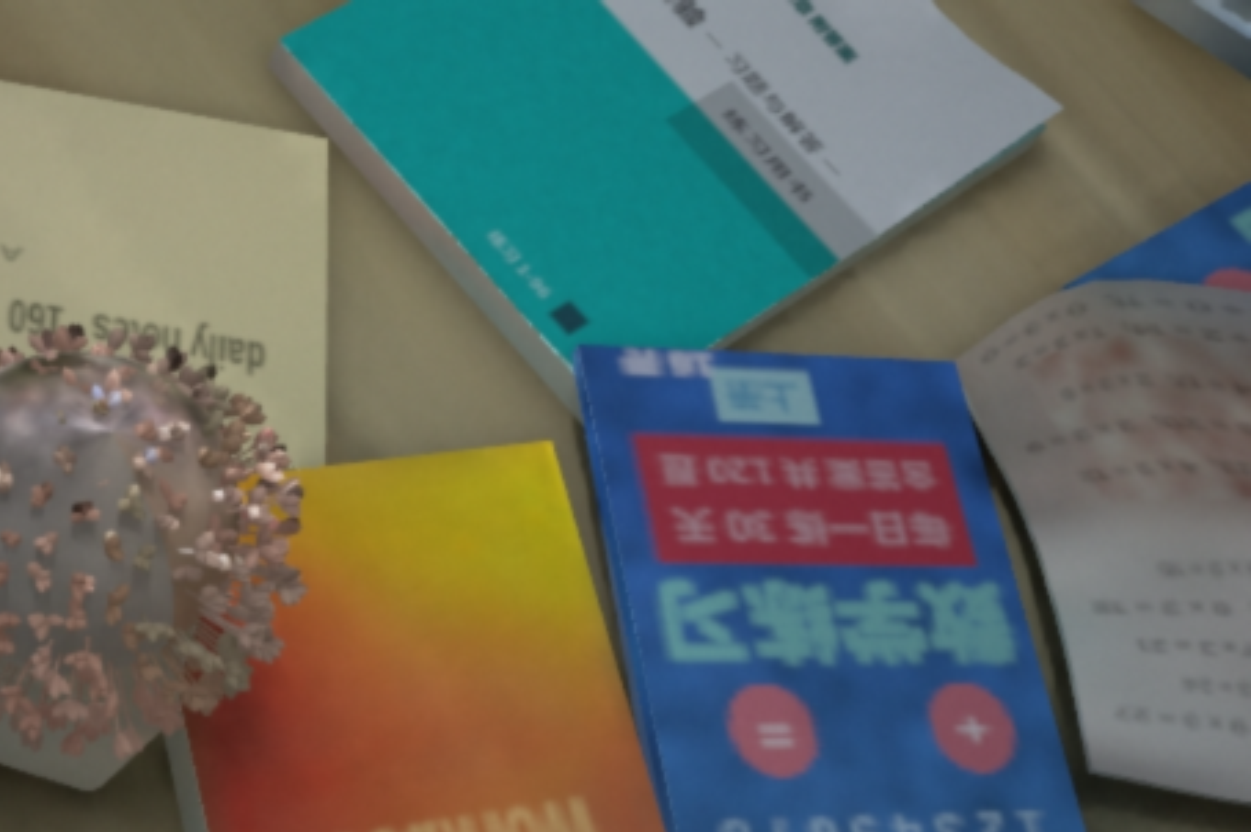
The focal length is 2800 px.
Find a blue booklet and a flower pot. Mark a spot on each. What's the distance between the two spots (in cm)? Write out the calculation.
Blue booklet: at (1216, 241), depth ≈ 115.1 cm
Flower pot: at (136, 475), depth ≈ 77.9 cm
Gap across the image ≈ 42.5 cm
Depth gap = 115.1 − 77.9 = 37.2 cm
Distance = √(gap across the image² + depth gap²) = √(42.5² + 37.2²) = 56.5 cm
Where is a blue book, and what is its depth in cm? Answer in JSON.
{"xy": [858, 588], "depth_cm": 99.9}
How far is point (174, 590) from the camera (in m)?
0.79
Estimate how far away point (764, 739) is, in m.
0.96
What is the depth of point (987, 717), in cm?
98.8
